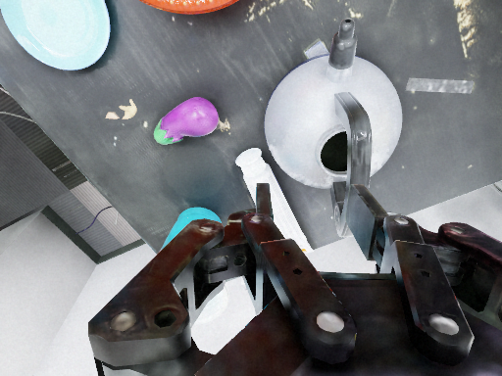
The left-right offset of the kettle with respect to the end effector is 4 cm to the right.
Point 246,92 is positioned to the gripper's left.
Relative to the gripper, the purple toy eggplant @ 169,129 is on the left.
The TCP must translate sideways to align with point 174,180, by 13 cm to the left.
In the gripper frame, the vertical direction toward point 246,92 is up.
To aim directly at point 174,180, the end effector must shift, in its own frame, down.
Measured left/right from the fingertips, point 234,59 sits 5 cm to the left.
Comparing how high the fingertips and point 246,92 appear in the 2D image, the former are lower.
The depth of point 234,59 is 33 cm.
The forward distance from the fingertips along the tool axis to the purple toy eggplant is 19 cm.
